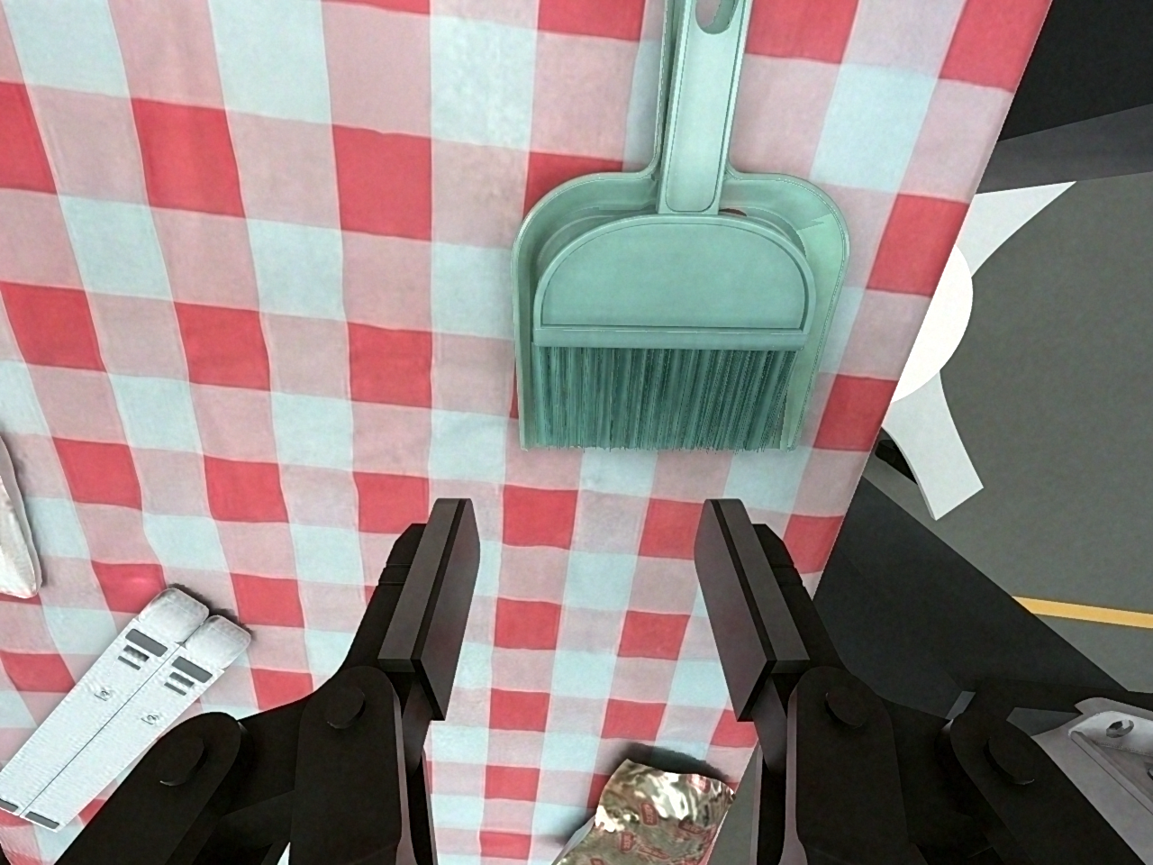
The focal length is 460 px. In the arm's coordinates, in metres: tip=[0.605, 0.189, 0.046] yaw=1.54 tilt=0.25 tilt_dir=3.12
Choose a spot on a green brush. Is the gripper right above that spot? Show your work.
Green brush: pixel (651, 268)
Going straight down, the gripper lands at: (582, 384)
Offset right in the picture ≈ 0.027 m
Offset up in the picture ≈ 0.053 m
Picture right, in the arm's axes = (cos(yaw), sin(yaw)) = (cos(1.54), sin(1.54)) = (0.031, 1.000)
Picture up, in the arm's axes = (-sin(yaw), cos(yaw)) = (-1.000, 0.031)
Move = offset right · picture right + offset up · picture up = 0.027 · (0.031, 1.000) + 0.053 · (-1.000, 0.031) = (-0.052, 0.029) m
Goal = tip + move = (0.605, 0.189) + (-0.052, 0.029) = (0.553, 0.218) m
Distance to move = √((-0.052)² + 0.029²) = 0.060 m
Lined up (within 0.02 m)? 0.060 ≥ 0.02, so no
